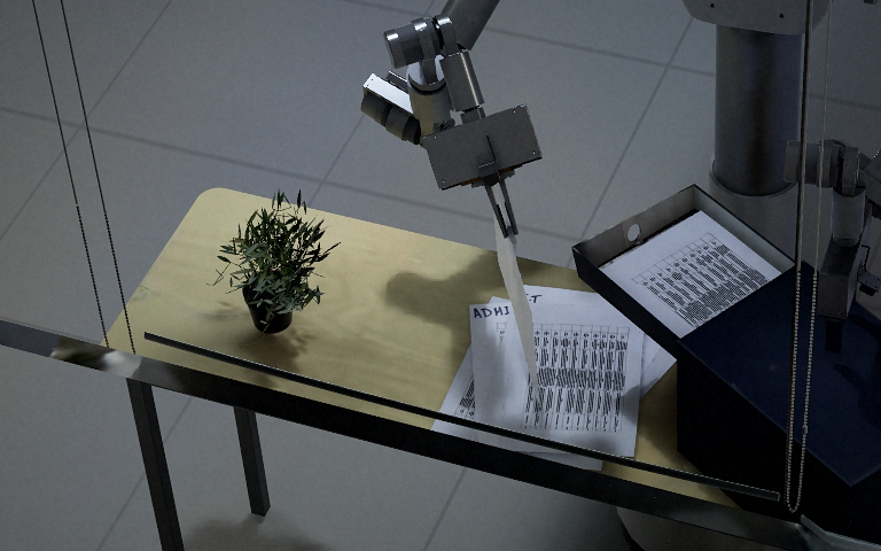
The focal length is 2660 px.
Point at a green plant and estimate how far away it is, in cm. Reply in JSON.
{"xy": [263, 286], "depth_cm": 433.1}
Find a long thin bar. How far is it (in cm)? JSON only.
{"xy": [762, 494], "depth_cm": 392.3}
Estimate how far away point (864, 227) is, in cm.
389.3
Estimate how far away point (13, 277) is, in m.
5.69
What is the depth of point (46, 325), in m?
5.58
